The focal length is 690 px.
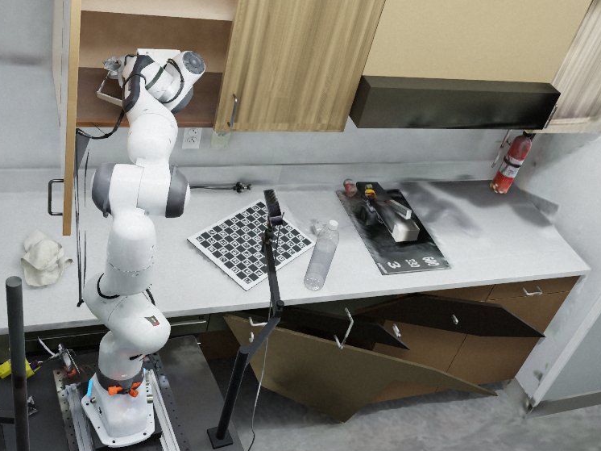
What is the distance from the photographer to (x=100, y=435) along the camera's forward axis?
1.80m

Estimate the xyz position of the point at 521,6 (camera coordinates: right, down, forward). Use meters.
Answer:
(0.723, -0.714, 2.229)

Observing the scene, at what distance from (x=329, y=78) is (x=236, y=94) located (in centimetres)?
30.5

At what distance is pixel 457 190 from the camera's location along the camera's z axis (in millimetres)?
3155

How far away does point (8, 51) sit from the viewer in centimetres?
213.3

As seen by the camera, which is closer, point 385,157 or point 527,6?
point 527,6

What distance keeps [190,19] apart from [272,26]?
1.331ft

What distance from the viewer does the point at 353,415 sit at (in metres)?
3.08

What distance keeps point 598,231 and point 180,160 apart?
5.672 ft

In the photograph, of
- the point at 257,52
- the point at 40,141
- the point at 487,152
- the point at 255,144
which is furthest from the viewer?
the point at 487,152

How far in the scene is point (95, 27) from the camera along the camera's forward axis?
7.095 ft

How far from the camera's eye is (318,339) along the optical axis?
8.610ft

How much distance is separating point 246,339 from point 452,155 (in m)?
1.31

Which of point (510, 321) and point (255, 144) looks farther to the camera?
point (510, 321)

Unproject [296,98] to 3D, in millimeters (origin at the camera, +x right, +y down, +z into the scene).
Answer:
(-12, -402, 2181)

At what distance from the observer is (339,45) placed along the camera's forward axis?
2099mm

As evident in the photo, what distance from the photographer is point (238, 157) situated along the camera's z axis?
8.927 ft
